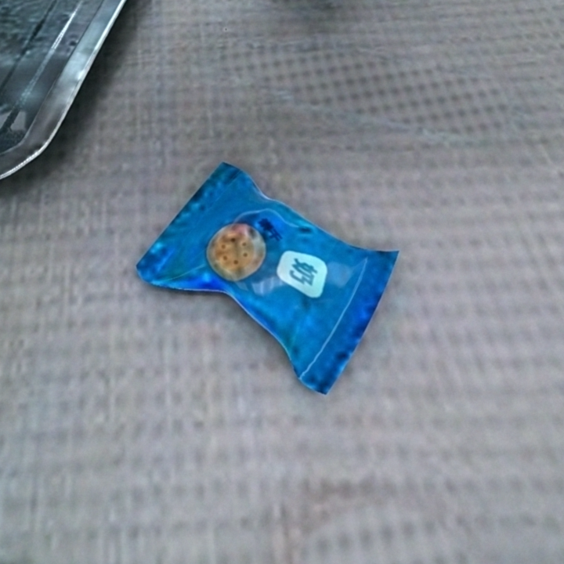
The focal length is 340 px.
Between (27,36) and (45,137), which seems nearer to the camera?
(45,137)

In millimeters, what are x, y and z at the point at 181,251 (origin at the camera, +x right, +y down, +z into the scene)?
(-44, -14, 149)

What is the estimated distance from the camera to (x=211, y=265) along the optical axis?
0.139m

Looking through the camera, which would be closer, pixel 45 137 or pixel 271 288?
pixel 271 288

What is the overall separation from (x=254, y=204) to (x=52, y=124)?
0.117 metres

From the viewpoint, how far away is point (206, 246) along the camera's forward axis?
0.142 m

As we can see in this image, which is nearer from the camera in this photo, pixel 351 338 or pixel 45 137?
pixel 351 338

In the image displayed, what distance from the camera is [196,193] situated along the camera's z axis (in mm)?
164

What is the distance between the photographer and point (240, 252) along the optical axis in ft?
0.455

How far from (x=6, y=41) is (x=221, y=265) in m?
0.219

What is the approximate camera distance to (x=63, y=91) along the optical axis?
0.178 m

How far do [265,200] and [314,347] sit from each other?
68mm

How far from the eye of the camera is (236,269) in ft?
0.450

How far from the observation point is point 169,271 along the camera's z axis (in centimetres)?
14.5

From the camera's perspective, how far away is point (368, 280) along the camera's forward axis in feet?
0.484

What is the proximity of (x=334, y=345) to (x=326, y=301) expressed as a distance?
18mm

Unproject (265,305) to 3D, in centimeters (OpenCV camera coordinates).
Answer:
(-0.7, 0.9, 13.3)
